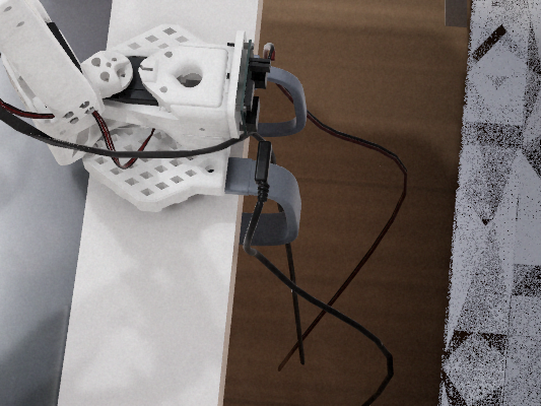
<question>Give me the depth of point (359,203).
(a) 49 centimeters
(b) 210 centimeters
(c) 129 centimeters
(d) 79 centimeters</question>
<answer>(b) 210 centimeters</answer>
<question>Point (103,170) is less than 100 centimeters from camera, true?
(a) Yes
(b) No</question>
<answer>(b) No</answer>
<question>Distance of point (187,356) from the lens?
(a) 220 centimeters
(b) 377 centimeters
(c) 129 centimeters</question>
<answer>(c) 129 centimeters</answer>
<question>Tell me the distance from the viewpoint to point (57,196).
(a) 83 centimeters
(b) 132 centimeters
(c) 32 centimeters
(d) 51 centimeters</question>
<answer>(b) 132 centimeters</answer>
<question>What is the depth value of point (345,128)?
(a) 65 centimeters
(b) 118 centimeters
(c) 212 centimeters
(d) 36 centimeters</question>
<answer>(c) 212 centimeters</answer>
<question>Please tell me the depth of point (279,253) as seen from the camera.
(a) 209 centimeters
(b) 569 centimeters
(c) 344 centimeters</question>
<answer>(a) 209 centimeters</answer>
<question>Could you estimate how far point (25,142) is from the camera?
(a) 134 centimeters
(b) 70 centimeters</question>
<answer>(a) 134 centimeters</answer>
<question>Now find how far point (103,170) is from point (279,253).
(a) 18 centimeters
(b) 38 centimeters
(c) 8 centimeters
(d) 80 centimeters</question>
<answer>(d) 80 centimeters</answer>
